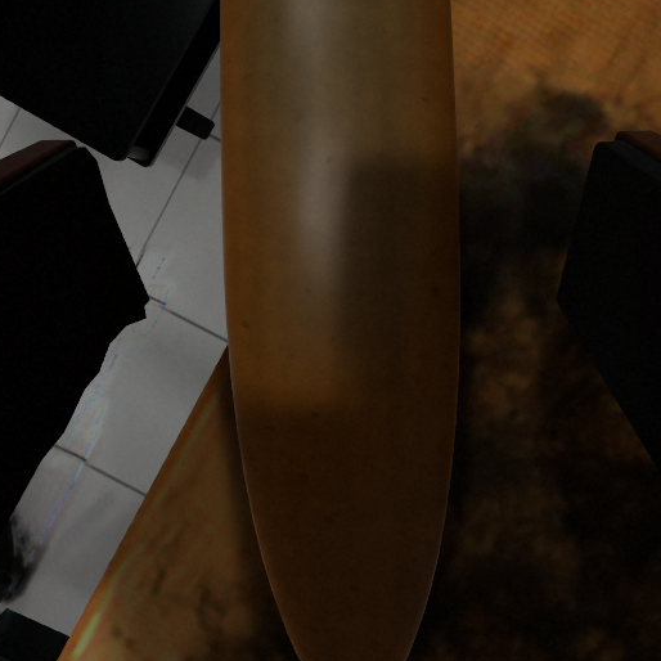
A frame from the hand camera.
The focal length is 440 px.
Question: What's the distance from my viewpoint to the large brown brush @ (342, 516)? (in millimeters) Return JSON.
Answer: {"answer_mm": 65}

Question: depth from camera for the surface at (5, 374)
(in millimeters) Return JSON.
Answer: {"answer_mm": 45}

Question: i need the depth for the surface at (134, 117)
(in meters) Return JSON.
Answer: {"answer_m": 0.62}

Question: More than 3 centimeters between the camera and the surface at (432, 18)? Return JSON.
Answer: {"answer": true}

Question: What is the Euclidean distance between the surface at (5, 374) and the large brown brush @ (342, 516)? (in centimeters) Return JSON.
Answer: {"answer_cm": 4}

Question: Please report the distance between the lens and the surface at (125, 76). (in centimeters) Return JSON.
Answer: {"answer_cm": 60}

